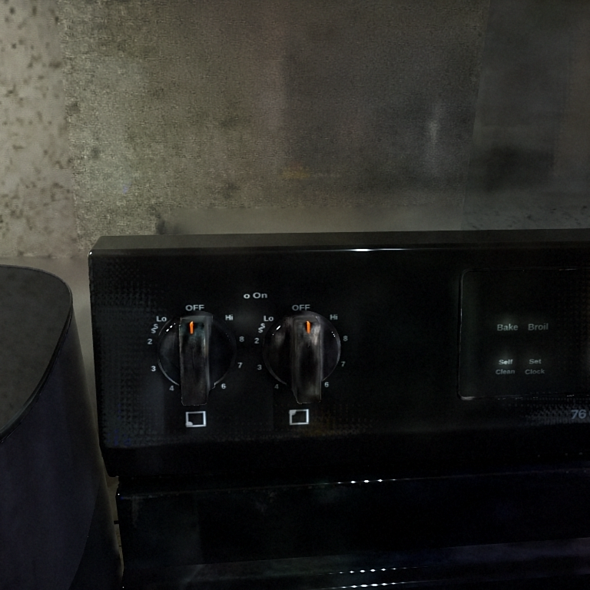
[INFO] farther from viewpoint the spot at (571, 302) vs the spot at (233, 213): The spot at (233, 213)
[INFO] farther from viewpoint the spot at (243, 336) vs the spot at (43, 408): The spot at (243, 336)
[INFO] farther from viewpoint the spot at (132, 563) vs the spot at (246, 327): The spot at (132, 563)
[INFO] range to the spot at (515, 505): 0.516 m
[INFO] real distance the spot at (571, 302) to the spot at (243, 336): 0.242 m
